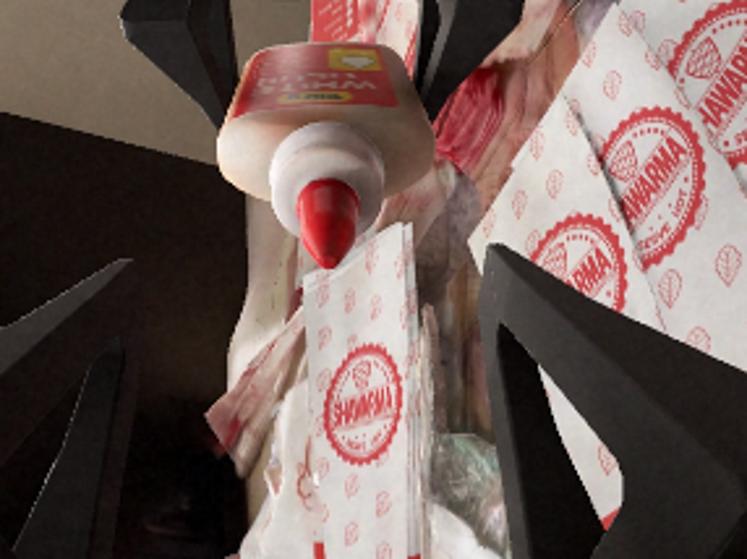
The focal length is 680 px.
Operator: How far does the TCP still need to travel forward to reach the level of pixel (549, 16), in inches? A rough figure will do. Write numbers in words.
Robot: Eleven inches
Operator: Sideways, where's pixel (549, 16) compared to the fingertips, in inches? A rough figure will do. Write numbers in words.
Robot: Right: five inches
